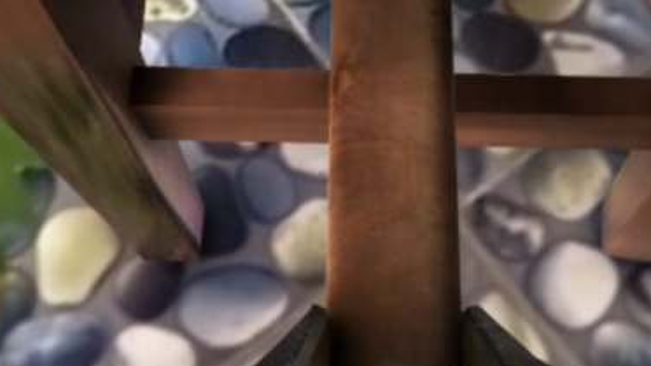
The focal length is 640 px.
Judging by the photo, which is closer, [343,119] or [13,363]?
[343,119]

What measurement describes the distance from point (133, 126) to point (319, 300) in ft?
0.465

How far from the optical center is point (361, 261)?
136mm

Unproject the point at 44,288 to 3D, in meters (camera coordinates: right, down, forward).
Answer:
(-0.137, 0.053, 0.333)

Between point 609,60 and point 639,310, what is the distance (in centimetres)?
14.0

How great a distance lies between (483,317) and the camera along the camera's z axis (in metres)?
0.127

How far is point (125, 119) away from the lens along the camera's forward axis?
0.671 ft

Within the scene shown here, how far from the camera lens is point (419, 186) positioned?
5.52 inches

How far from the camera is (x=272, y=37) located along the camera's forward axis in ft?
1.210

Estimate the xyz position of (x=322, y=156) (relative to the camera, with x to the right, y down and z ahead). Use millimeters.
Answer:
(-1, -14, 344)

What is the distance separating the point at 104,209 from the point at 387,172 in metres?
0.156

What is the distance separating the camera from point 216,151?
13.75 inches

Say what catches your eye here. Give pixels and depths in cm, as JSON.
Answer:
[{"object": "wooden offcut", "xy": [417, 233], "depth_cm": 13.7}]

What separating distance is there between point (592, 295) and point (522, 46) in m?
0.143

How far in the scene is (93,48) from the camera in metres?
0.177

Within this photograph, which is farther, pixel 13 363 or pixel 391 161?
pixel 13 363

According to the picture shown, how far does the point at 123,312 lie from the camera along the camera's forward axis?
0.325 metres

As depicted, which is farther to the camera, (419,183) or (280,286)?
(280,286)
